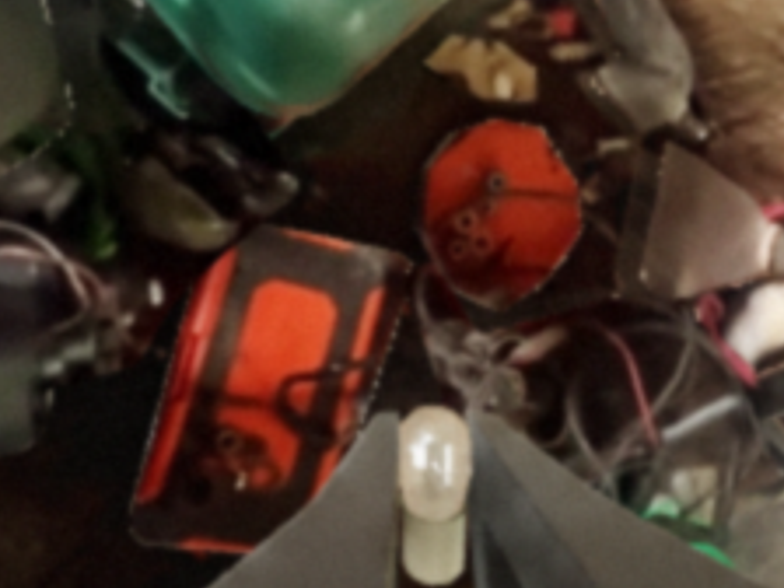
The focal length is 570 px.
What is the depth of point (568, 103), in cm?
36.7
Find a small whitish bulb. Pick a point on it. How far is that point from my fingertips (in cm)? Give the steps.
Where the fingertips would meet: at (432, 450), depth ≈ 8.6 cm
Small whitish bulb: at (425, 551), depth ≈ 8.2 cm
Ahead = object depth - fingertip depth = 8.2 - 8.6 = -0.4 cm
Right of the fingertips ≈ -0.1 cm
Down from the fingertips ≈ 1.4 cm
Straight-line distance = √(ahead² + right² + down²) = √((-0.4)² + (-0.1)² + 1.4²) = 1.5 cm
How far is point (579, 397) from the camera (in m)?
0.302
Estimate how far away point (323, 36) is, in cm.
12.8
